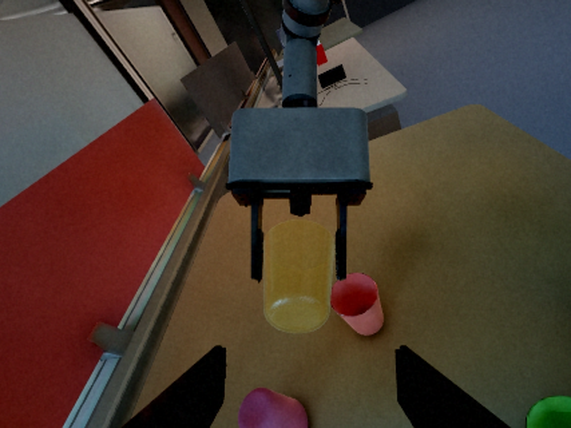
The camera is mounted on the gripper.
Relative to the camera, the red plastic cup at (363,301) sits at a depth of 46.5 cm.
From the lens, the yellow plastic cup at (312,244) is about 24.8 cm away.
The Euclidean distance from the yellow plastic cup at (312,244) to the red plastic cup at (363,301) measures 27.2 cm.
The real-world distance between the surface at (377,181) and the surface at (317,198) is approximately 17.3 cm.
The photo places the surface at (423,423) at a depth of 10.3 cm.
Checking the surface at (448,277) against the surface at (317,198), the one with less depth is the surface at (448,277).
